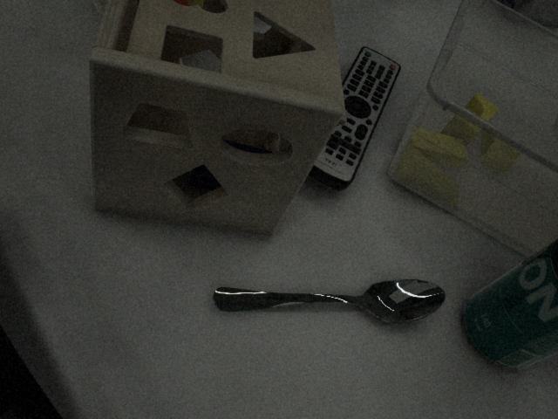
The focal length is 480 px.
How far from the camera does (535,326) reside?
32.9cm

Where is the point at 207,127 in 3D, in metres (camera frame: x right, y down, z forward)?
(-0.042, -0.048, 0.279)

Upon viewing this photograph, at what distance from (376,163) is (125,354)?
290 mm

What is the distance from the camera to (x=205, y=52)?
0.482 m

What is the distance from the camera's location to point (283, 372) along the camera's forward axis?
0.326m

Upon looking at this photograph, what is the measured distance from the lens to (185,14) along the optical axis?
0.296m

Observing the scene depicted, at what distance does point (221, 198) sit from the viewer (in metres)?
0.338

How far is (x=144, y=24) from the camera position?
10.99 inches

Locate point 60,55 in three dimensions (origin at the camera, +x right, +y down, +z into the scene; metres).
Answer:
(-0.196, -0.138, 0.422)

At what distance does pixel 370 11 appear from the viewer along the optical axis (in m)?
0.624

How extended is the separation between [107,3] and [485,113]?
1.312ft

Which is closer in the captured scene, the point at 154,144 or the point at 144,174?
the point at 154,144

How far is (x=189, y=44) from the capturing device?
38.4cm

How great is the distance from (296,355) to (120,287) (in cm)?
13.2

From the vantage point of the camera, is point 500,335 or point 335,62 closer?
point 335,62

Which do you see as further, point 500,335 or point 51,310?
point 500,335

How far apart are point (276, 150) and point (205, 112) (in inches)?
5.51
